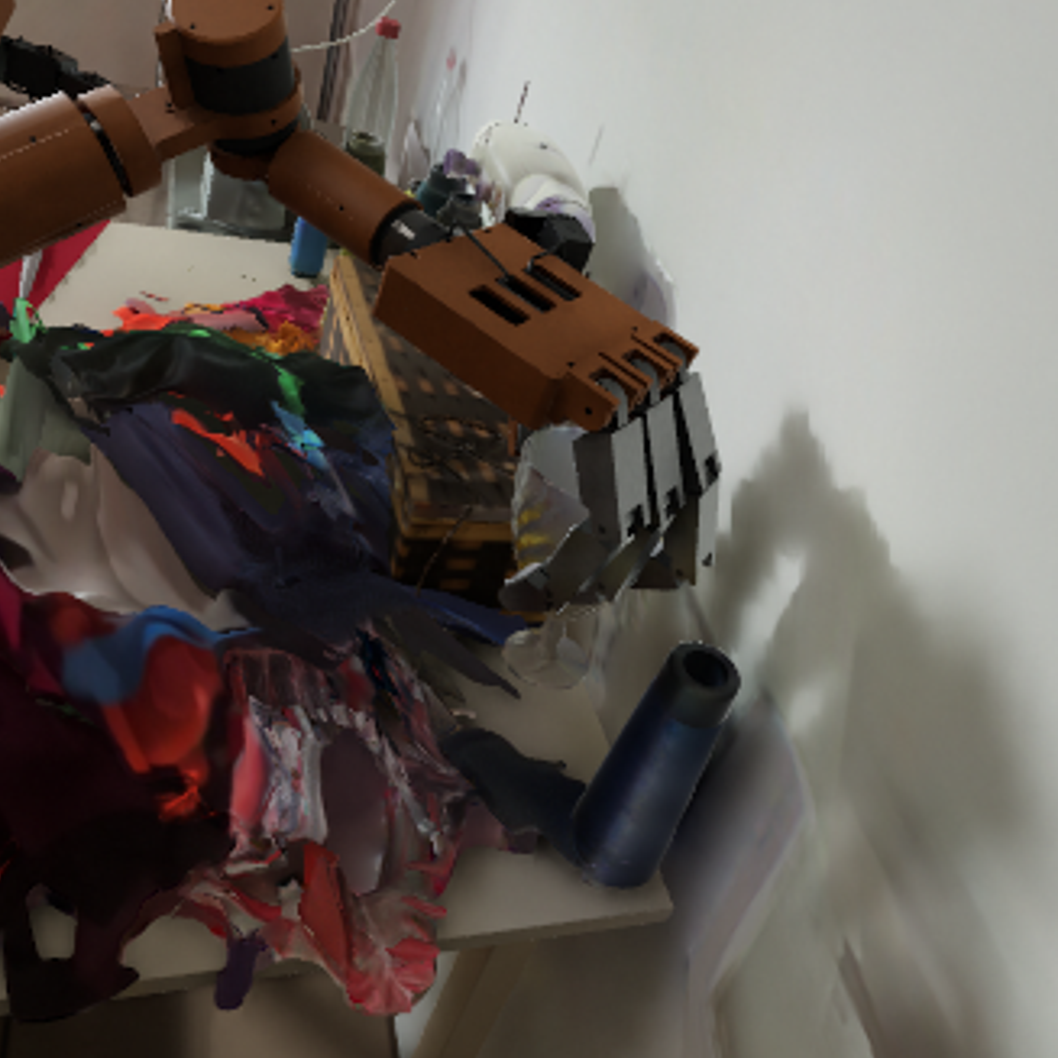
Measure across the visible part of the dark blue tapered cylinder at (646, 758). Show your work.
Physical span ≈ 5.7 cm
Edges: (615, 743), (695, 783)
Span in the image = √((695 − 615)² + (783 − 743)²) = 89 px
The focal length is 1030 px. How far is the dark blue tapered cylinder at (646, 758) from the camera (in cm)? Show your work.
Distance = focal length × physical span / span in the image = 1030 × 5.7 / 89 = 66.0 cm
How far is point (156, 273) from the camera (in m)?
1.202
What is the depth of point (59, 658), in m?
0.688
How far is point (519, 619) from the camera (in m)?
0.892
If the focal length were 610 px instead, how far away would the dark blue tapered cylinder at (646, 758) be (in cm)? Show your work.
Distance = focal length × physical span / span in the image = 610 × 5.7 / 89 = 39.1 cm
